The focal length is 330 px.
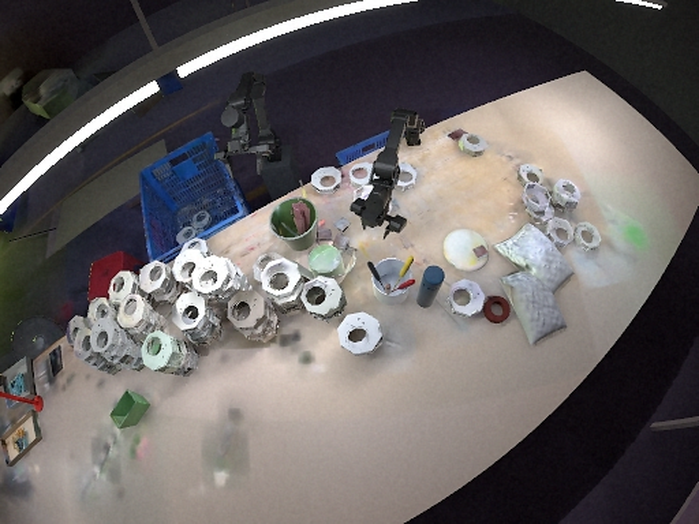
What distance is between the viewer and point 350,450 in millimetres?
844

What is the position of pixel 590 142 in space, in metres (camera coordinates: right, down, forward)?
(1.295, -0.642, 1.335)

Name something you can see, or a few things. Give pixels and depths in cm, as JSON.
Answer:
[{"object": "green bucket", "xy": [288, 239], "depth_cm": 102.6}]

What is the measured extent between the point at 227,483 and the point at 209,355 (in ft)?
1.431

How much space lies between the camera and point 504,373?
35.59 inches

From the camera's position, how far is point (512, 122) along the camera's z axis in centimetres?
141.2

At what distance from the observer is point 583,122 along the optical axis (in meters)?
1.413

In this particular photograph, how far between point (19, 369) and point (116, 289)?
951mm

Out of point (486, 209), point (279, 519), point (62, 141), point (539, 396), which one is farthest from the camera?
point (486, 209)

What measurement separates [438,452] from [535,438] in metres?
1.077

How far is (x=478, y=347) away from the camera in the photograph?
3.122ft

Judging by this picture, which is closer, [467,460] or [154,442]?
[467,460]

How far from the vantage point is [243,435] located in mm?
878

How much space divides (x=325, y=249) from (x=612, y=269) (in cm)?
113.6

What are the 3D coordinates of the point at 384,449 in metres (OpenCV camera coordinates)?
(0.101, 0.546, 0.838)

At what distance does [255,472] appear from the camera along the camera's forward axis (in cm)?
82.3

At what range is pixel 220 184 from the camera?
6.129ft

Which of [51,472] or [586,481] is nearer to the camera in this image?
[51,472]
